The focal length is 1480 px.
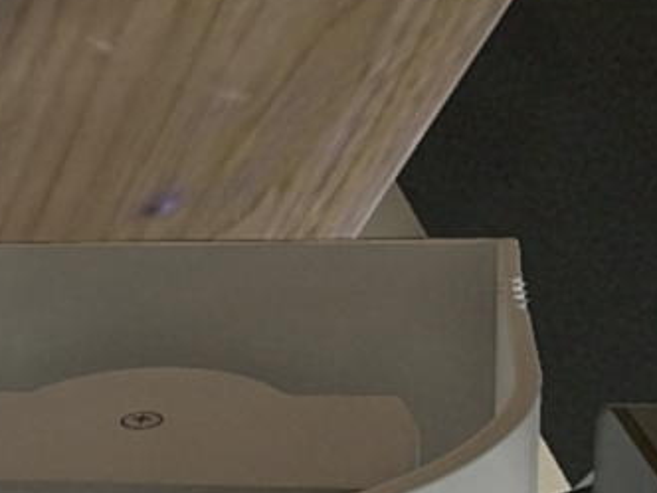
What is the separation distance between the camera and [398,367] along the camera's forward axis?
0.19m

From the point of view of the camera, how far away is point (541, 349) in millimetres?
665

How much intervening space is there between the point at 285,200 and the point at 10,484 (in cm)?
18.2

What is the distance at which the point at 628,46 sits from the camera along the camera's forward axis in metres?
0.63

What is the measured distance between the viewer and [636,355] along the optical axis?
2.019 feet

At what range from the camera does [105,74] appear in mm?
248

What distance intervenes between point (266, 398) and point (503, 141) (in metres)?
0.51

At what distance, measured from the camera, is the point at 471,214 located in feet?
2.26

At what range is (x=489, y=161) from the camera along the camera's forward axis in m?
0.67

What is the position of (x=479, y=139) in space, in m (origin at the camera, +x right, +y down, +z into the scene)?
(0.067, -0.048, 0.674)

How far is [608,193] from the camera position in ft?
2.00

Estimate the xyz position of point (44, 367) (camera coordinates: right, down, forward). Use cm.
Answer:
(-3.7, 1.6, 19.4)

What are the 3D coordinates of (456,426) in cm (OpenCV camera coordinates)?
(1.6, 2.3, 19.2)

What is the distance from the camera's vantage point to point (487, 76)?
0.66 metres

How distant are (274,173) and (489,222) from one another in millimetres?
385
